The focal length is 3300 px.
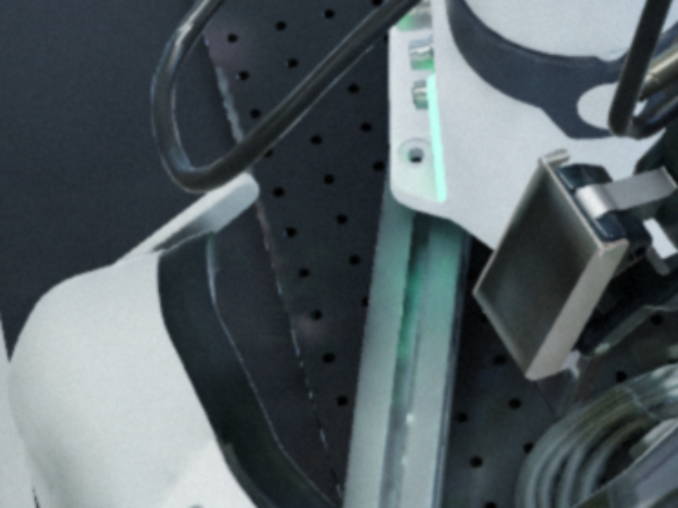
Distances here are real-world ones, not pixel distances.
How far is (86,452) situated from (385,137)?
314 millimetres

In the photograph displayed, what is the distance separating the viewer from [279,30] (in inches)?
65.65

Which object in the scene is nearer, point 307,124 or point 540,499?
point 540,499

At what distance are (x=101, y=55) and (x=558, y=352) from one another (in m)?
0.806

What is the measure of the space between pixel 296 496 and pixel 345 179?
11.72 inches

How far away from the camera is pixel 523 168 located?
145.3 cm

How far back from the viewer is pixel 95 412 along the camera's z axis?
1.371m

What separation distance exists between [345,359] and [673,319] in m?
0.154

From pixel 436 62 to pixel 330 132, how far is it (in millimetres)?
176

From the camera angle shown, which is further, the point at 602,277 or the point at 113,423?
the point at 113,423

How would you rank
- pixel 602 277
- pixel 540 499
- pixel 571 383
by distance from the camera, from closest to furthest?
pixel 602 277 < pixel 571 383 < pixel 540 499

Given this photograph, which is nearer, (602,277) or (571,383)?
(602,277)

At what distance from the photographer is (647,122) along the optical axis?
2.696 ft

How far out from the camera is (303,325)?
1.557 metres

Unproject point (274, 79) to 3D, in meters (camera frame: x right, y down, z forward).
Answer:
(-0.032, -0.087, 1.642)

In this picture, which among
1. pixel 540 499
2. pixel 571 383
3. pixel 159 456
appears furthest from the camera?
pixel 540 499

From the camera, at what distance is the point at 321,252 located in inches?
62.19

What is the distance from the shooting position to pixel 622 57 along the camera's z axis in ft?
4.540

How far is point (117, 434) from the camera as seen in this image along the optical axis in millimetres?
1363

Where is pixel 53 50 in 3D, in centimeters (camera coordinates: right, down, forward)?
(-14.5, -10.4, 168.0)

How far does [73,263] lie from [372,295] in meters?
0.170

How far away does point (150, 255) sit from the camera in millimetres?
1425

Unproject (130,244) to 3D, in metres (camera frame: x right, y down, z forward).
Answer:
(-0.102, -0.004, 1.606)
